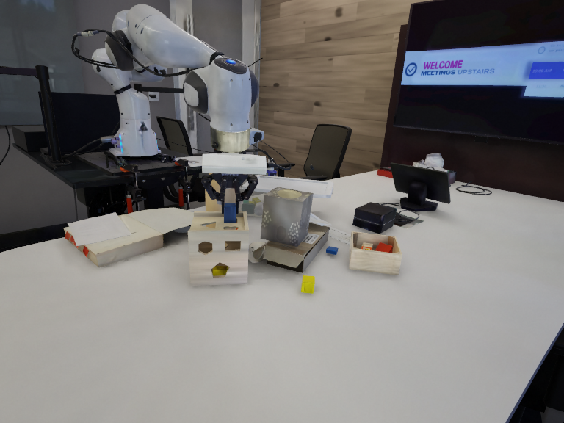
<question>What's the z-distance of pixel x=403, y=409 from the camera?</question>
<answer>50.0 cm</answer>
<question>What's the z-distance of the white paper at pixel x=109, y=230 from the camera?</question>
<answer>97.0 cm</answer>
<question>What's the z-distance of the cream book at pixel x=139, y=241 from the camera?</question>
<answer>91.9 cm</answer>
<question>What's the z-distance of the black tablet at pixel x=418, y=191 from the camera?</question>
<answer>145.5 cm</answer>
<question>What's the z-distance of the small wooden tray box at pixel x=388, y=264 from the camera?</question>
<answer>88.8 cm</answer>
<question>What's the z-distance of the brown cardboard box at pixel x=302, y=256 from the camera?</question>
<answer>86.0 cm</answer>
